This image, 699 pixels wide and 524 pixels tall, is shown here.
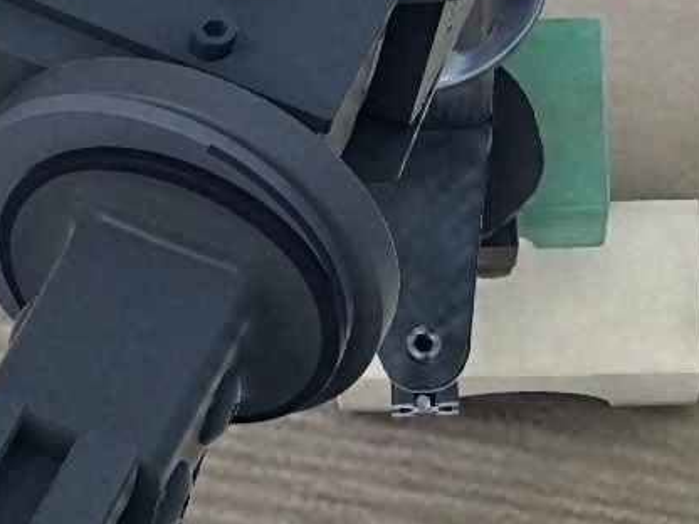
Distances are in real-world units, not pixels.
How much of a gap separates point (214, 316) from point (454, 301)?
16.4 centimetres

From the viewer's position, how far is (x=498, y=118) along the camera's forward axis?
67.2 cm

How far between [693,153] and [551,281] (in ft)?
0.161

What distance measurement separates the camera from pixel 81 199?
19.83 inches

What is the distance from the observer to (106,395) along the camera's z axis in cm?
48.8

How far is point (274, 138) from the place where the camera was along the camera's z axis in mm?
496

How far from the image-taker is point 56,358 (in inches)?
19.30

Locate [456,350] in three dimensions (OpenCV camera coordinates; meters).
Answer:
(0.015, 0.012, 0.657)

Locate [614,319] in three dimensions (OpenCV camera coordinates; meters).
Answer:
(0.044, 0.010, 0.767)

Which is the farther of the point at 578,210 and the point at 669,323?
the point at 669,323

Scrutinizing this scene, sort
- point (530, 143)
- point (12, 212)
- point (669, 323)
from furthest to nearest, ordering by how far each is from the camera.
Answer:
point (669, 323) > point (530, 143) > point (12, 212)

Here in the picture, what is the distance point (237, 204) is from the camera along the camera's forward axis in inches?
19.53

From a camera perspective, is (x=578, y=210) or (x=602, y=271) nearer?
(x=578, y=210)

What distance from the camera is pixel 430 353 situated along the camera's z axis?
65.4cm

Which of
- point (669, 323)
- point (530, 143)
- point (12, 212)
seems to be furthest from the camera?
point (669, 323)

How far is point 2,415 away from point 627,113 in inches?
13.22

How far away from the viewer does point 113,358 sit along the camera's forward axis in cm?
49.1

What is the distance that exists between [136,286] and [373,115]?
6.2 cm

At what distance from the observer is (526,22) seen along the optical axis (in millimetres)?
619

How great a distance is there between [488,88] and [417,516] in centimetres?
16.2

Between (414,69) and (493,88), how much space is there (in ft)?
0.436

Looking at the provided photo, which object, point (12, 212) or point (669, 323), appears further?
point (669, 323)

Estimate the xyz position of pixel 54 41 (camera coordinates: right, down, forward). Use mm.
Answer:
(-32, -24, 511)
